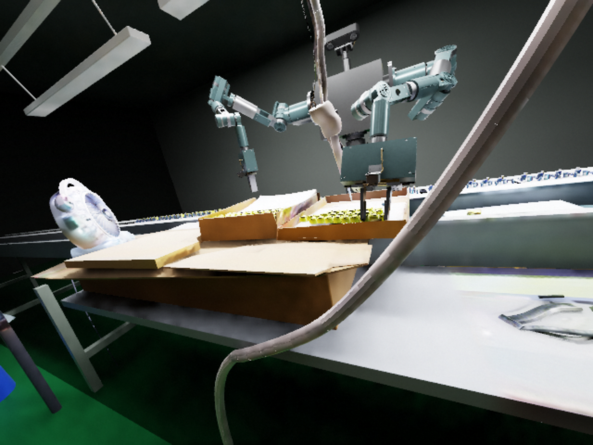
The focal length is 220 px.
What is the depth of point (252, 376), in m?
1.09
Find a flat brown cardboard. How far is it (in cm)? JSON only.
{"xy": [174, 258], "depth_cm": 52.1}
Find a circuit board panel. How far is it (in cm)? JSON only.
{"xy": [485, 183], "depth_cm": 66.0}
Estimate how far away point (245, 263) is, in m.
0.42
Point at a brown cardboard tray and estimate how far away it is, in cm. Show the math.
Position in the image: (214, 232)
Opposite edges: (198, 222), (296, 215)
Apparent size = sqrt((296 - 198)^2 + (222 - 215)^2) = 98 px
Physical size ≈ 28.6 cm
Distance from the camera = focal length * physical size / apparent size = 220 * 28.6 / 98 = 64.2 cm
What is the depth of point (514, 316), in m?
0.35
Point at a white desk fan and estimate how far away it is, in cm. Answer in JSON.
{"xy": [78, 211], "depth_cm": 70.0}
